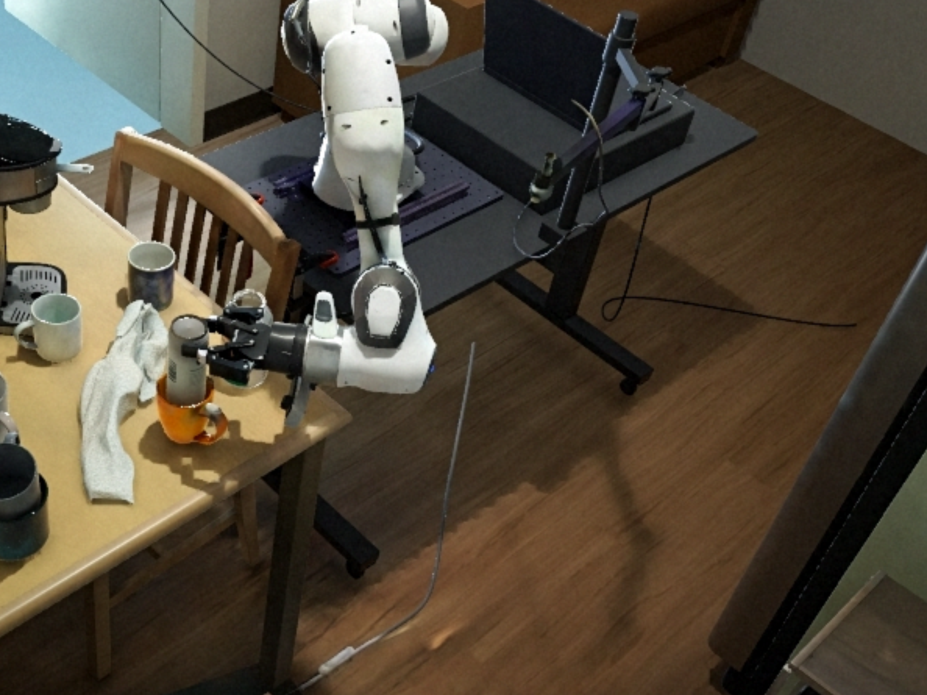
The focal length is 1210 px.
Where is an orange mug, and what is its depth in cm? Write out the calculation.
Position in the image: (170, 419)
Edge pixels: (157, 408), (219, 408)
Span in pixels = 219 - 157 = 62 px
Real span ≈ 9.4 cm
Distance from the camera = focal length · real span / span in pixels = 1210 · 9.4 / 62 = 183.5 cm
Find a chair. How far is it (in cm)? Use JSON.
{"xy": [275, 244], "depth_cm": 207.7}
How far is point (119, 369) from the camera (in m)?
1.866
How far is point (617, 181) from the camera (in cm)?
249.8
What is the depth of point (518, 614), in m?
2.661
